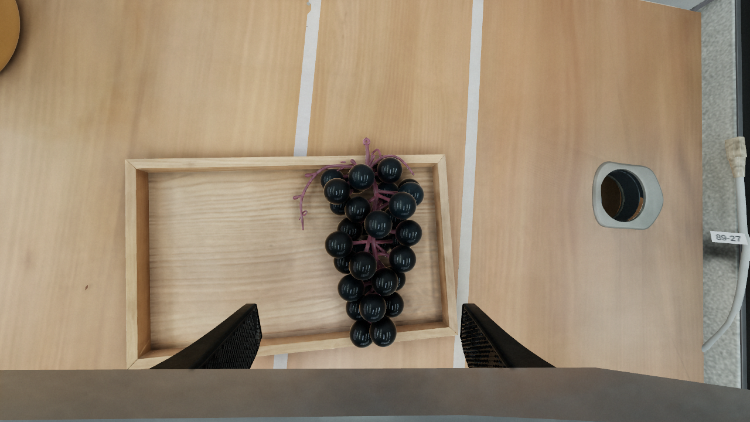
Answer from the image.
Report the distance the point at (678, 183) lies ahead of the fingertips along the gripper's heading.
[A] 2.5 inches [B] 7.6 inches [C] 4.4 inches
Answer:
B
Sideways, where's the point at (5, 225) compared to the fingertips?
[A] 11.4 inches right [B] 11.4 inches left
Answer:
B
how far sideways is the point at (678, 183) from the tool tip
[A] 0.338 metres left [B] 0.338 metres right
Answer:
B
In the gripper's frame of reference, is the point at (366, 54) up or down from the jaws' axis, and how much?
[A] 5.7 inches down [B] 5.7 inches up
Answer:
B
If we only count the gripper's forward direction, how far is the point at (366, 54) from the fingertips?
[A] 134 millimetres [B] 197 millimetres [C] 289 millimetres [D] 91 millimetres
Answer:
B
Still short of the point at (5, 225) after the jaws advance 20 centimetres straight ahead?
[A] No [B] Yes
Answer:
A
